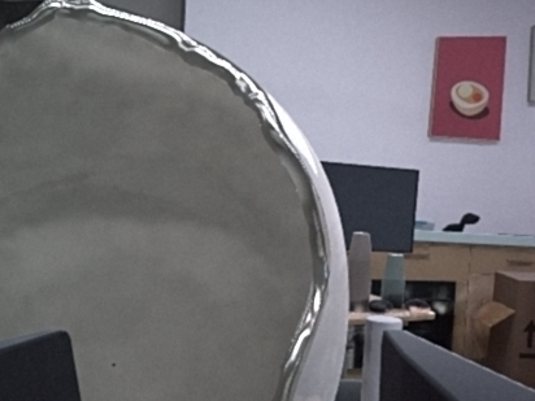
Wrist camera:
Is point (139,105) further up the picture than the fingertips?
Yep
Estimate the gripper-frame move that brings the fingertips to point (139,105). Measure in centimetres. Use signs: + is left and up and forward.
[4.0, 2.2, 10.1]
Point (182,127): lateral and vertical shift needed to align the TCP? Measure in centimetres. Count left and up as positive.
[2.8, 1.6]
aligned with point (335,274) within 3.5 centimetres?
Yep
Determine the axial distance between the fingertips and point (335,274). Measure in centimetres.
3.6
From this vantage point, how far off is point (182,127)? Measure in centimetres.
16.2
